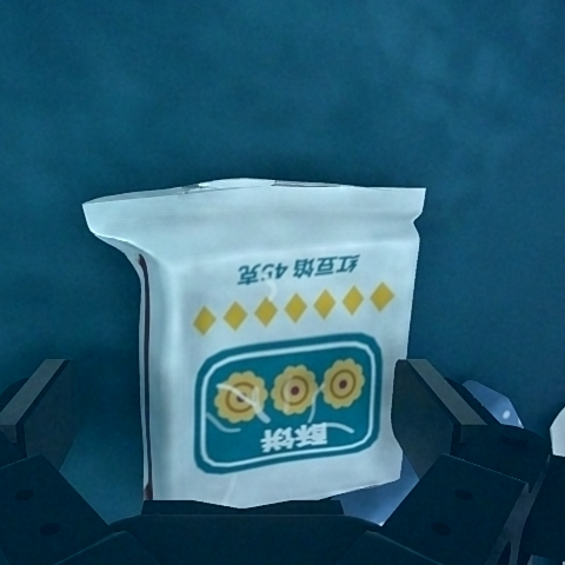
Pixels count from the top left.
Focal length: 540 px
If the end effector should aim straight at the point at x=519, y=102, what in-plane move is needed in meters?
0.094 m right, then 0.078 m up
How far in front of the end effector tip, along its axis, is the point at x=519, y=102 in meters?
approx. 0.048 m
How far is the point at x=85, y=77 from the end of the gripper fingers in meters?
approx. 0.090 m
